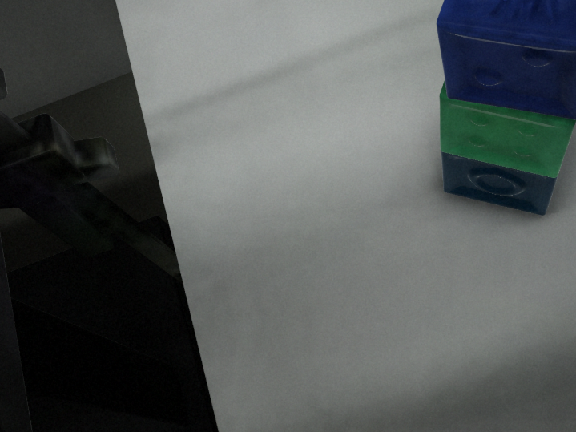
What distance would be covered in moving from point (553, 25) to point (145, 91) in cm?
28.8

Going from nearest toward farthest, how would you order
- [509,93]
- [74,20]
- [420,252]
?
[509,93] < [420,252] < [74,20]

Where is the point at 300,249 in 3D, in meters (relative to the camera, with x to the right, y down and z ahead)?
(0.007, 0.019, 0.409)

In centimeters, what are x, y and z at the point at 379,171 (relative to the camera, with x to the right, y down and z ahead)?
(5.2, -2.5, 41.5)

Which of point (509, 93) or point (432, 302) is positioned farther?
point (432, 302)

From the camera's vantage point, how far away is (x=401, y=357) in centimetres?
37.7

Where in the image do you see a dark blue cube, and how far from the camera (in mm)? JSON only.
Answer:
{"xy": [489, 180], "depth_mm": 371}

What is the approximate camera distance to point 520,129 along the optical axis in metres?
0.307

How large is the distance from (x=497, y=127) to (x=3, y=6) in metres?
0.911

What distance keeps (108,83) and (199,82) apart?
2.732 ft

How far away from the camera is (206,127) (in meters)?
0.451

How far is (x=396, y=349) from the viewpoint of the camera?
1.243ft

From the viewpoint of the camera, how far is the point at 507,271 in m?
0.380

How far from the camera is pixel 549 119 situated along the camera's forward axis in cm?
28.9

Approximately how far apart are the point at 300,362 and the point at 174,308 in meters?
0.488

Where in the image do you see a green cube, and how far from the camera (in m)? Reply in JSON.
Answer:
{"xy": [509, 147], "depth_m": 0.327}

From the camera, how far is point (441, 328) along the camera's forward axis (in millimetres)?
377

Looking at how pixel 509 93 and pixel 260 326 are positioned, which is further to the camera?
pixel 260 326

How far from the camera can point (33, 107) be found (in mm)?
1256
